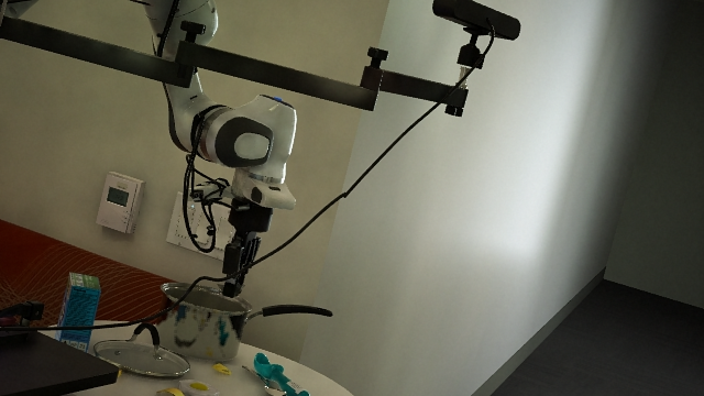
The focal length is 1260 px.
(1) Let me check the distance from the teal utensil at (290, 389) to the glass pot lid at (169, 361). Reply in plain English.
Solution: As the crow flies, the teal utensil at (290, 389) to the glass pot lid at (169, 361) is 0.21 metres.
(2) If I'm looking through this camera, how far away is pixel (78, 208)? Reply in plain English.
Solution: The image puts pixel (78, 208) at a depth of 2.75 metres.
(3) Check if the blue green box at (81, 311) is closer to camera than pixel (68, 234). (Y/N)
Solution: Y.
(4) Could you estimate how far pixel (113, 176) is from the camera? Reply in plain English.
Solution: Pixel (113, 176) lies at roughly 2.68 metres from the camera.
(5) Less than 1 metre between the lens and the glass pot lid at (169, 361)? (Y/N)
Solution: N.
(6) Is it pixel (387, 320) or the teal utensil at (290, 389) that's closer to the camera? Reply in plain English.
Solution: For pixel (387, 320) versus the teal utensil at (290, 389), closer to the camera is the teal utensil at (290, 389).
